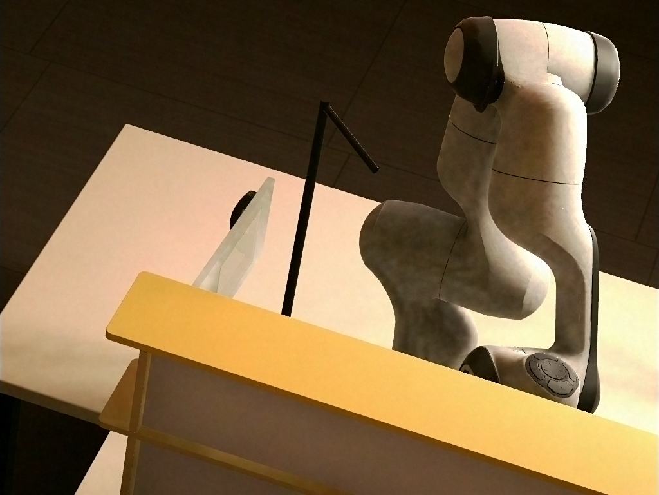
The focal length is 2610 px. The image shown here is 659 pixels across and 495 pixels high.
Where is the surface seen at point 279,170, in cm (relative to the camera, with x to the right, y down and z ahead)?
(-9.2, -14.2, 480.3)

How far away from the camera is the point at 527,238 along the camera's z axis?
10.234 ft

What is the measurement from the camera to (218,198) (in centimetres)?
400.0

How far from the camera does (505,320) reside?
12.727 feet

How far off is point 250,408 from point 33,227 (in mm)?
1668

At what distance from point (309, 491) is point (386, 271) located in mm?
482

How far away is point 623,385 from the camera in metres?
3.804

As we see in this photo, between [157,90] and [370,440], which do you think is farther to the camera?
[157,90]

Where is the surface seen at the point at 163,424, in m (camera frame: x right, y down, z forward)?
(-0.192, 0.205, 3.028)

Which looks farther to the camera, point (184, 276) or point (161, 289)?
point (184, 276)

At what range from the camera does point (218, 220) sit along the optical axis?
3959mm

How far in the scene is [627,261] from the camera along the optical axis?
4750 mm

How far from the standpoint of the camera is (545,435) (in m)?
2.926

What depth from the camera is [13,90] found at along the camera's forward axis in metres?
4.870

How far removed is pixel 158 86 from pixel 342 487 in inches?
81.14

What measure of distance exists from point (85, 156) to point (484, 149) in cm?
159.6

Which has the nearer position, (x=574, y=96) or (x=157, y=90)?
(x=574, y=96)
